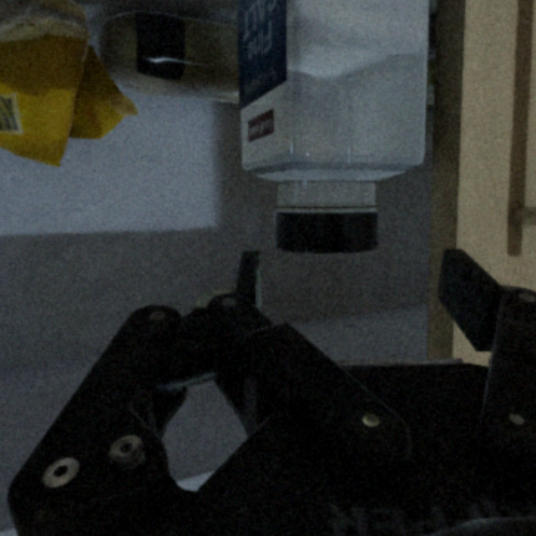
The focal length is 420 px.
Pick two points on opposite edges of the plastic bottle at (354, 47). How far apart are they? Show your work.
True size ≈ 9.6 cm
Opposite edges: (238, 44), (429, 50)
Size in pixels = sqrt((429 - 238)^2 + (50 - 44)^2) = 191 px
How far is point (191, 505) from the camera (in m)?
0.071
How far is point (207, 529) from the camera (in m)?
0.062
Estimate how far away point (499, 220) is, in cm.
21.8
